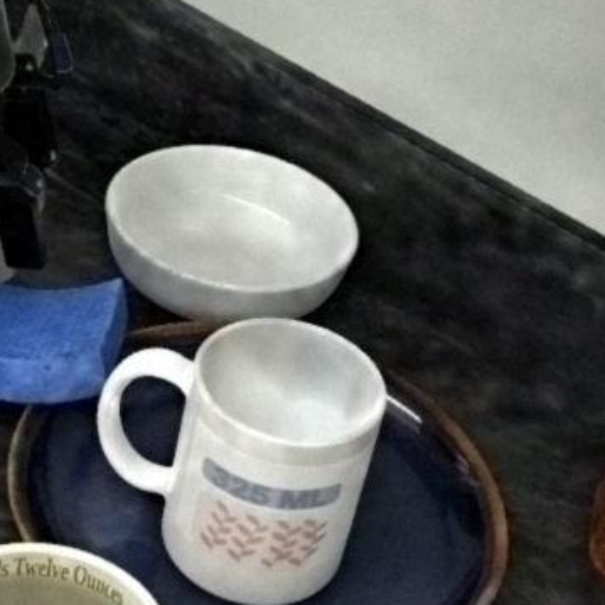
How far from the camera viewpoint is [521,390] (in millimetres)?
810

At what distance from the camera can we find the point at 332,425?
0.657 meters

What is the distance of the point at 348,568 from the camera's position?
66.2 cm

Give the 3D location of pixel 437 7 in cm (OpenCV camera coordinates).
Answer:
(6.9, -15.2, 77.1)

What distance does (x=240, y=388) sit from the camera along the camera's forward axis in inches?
25.79

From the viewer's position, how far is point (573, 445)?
78.0 cm

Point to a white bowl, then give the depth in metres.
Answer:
[186, 243], 0.845 metres

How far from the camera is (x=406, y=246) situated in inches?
32.50

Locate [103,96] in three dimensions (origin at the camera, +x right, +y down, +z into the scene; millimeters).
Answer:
(-126, -130, 936)

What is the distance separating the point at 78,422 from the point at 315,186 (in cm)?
22.2

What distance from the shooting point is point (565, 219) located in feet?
2.507

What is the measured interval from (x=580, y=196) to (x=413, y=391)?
0.431 feet

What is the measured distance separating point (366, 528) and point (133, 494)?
10.8 centimetres

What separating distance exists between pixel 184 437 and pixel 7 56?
0.586ft

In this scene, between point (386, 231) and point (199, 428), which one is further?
point (386, 231)

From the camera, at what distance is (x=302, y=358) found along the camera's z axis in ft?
2.127

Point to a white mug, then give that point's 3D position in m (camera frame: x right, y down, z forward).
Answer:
[282, 476], at (-0.008, 0.069, 0.586)

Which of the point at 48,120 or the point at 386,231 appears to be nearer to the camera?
the point at 48,120
